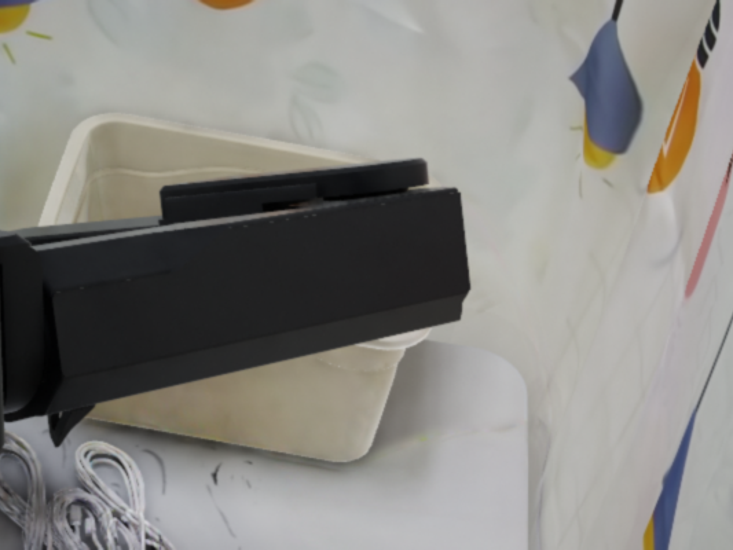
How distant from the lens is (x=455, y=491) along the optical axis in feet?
5.48

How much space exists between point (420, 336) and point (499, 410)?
0.700 feet

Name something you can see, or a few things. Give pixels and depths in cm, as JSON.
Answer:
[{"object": "white cable hank", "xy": [28, 514], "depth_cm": 156.4}]

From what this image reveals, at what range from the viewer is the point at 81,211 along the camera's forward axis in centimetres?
169.5

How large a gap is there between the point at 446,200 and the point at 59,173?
490 mm

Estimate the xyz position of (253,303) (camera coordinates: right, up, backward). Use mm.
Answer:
(-62, -16, -1131)

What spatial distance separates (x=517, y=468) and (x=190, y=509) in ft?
0.92

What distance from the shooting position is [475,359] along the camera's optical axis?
1794 mm

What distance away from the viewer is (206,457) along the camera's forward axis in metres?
1.66

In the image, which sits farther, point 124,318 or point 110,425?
point 110,425

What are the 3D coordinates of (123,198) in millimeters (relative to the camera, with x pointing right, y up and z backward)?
(-208, 65, -1745)

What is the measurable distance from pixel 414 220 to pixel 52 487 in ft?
1.67

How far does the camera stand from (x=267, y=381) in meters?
1.61

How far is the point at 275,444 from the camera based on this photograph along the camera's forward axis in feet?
5.44

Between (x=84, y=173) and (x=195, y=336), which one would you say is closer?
(x=195, y=336)

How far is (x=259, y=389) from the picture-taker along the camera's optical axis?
1618mm

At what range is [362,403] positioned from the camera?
1618 millimetres

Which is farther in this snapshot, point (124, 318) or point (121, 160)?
point (121, 160)
